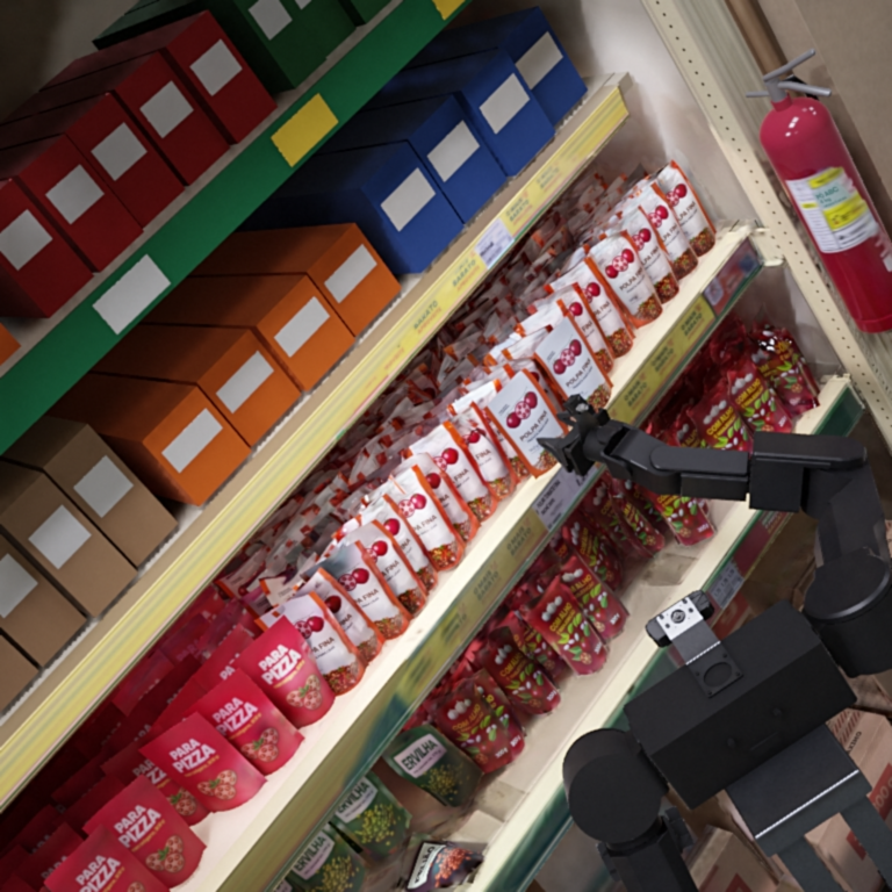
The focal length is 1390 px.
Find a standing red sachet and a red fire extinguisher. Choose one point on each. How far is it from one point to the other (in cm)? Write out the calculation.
Standing red sachet: pixel (540, 689), depth ≈ 249.3 cm
Red fire extinguisher: pixel (797, 137), depth ≈ 232.8 cm
Gap across the image ≈ 103.9 cm
Depth gap = 249.3 − 232.8 = 16.5 cm
Distance = √(gap across the image² + depth gap²) = √(103.9² + 16.5²) = 105.2 cm
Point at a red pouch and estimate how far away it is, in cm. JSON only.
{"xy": [180, 755], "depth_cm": 211.7}
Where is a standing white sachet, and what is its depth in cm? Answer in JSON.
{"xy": [361, 570], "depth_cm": 221.9}
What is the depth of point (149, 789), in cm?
206.8
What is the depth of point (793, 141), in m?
2.332
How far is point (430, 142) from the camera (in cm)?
234.5
